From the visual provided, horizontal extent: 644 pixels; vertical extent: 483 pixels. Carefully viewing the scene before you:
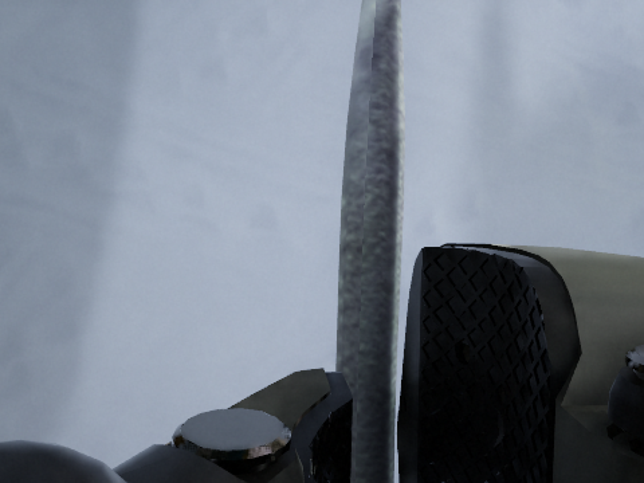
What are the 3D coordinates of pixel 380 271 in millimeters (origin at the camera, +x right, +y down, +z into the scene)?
(9, 4, 90)

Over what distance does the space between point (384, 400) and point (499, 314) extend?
0.108ft

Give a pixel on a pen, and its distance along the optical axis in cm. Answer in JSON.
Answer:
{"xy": [380, 146], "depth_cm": 9.3}

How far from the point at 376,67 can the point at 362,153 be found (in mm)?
14

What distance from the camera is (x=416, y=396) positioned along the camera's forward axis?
0.076 metres

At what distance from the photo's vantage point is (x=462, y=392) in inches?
2.65

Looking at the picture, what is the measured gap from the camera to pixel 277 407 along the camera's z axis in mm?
68

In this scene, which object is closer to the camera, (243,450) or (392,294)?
(243,450)

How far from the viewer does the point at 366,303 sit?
0.090 metres

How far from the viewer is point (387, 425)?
8.9cm

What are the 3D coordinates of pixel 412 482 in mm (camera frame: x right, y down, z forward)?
(11, 31, 78)

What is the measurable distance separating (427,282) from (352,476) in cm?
3.4

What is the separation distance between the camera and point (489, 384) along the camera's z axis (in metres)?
0.063

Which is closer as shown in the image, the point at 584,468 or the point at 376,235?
the point at 584,468

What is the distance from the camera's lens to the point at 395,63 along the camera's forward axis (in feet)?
0.315

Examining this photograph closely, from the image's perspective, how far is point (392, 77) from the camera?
0.312 ft

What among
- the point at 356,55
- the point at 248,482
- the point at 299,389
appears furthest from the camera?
the point at 356,55
